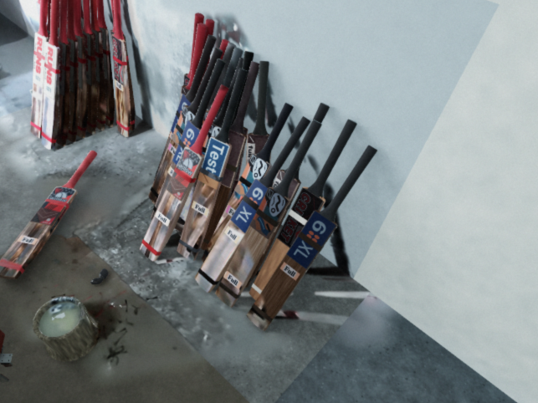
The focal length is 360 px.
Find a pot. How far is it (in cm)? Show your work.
Position in the image: (83, 325)
Opposite edges: (46, 302), (86, 355)
Size in the image = sqrt((86 - 46)**2 + (355 - 302)**2) = 66 px
Physical size ~ 25.6 cm
Distance from the camera = focal length * physical size / size in the image = 360 * 25.6 / 66 = 139.6 cm
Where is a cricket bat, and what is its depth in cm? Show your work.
Position in the image: (50, 217)
Opposite edges: (38, 209), (58, 224)
Size in the image = sqrt((58 - 38)**2 + (224 - 209)**2) = 25 px
Physical size ~ 13.1 cm
Distance from the camera = focal length * physical size / size in the image = 360 * 13.1 / 25 = 188.6 cm
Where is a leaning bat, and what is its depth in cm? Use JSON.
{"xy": [198, 40], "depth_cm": 150.0}
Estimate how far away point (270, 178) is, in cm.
147.2
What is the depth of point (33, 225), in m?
1.75
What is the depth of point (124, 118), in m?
2.21
